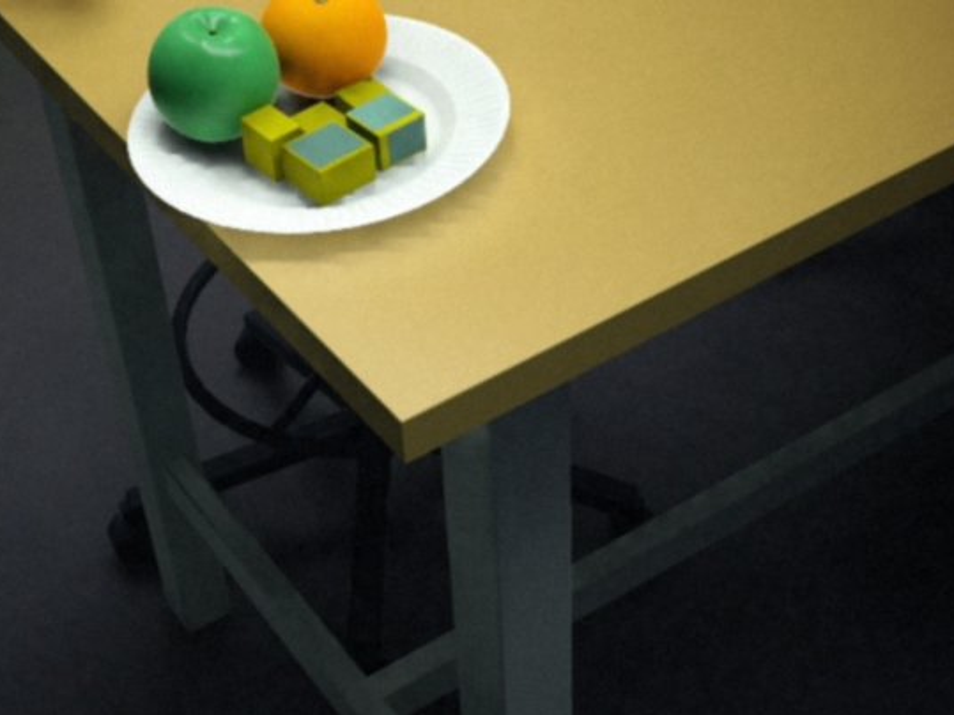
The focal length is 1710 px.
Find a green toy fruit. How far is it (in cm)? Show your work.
Location: (229, 64)
Opposite edges: (213, 7), (213, 141)
Span in pixels = 141 - 7 = 134 px
Actual span ≈ 7.8 cm
Distance = focal length * actual span / span in pixels = 1710 * 7.8 / 134 = 99.5 cm
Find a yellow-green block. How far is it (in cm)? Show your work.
Location: (390, 121)
Opposite edges: (374, 99), (406, 159)
Span in pixels = sqrt((406 - 374)^2 + (159 - 99)^2) = 68 px
Actual span ≈ 4.0 cm
Distance = focal length * actual span / span in pixels = 1710 * 4.0 / 68 = 100.6 cm
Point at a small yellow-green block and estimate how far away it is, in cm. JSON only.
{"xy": [262, 124], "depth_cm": 97.6}
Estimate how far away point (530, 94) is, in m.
1.03
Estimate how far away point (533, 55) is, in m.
1.06
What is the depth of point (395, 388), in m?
0.85
